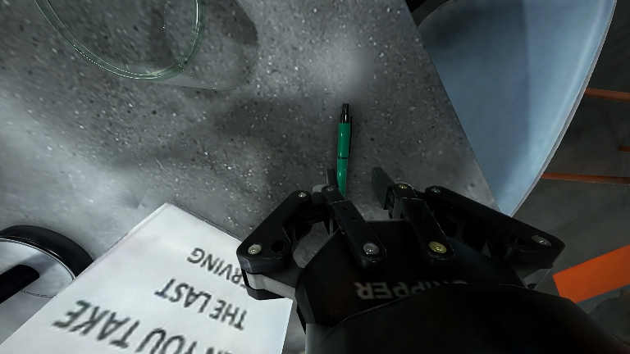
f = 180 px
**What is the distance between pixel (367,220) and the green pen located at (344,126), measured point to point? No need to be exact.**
4 inches.

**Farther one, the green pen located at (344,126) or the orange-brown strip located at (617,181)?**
The orange-brown strip.

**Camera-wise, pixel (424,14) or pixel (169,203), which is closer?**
Pixel (169,203).

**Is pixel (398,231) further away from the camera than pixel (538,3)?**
No.

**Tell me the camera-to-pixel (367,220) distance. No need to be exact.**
4 inches.

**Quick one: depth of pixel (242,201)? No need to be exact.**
9 inches.

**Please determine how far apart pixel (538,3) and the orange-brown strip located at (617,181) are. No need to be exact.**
59 inches.

